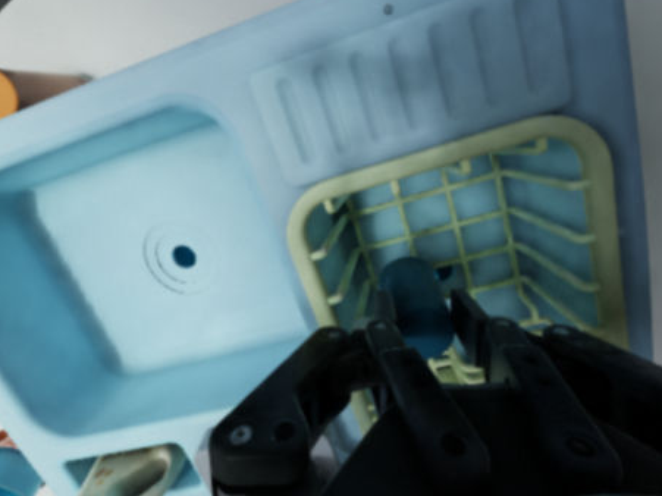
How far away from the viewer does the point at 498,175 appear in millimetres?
174

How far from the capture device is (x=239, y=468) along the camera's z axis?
74 millimetres

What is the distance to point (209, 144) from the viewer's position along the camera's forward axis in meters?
0.198

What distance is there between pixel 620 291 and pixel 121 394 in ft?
1.065

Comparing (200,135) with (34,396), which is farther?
(34,396)

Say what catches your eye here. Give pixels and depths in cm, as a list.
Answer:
- yellow green dish rack [601,166]: 11.2 cm
- blue cup [16,477]: 31.3 cm

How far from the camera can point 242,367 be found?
0.231 m

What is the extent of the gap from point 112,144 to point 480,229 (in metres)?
0.226

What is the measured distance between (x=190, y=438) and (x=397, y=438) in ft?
0.605

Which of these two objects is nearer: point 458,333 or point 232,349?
point 458,333

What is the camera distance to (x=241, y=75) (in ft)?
0.410

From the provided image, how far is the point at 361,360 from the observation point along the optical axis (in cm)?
11.8

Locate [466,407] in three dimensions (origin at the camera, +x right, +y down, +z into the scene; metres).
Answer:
(0.037, 0.041, 0.084)

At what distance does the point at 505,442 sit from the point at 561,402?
0.017 metres

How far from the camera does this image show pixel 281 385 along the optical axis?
9.3 cm

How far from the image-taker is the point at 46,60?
0.233 metres

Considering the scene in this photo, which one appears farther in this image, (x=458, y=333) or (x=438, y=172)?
(x=438, y=172)

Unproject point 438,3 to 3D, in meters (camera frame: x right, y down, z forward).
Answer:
(0.041, -0.094, 0.103)
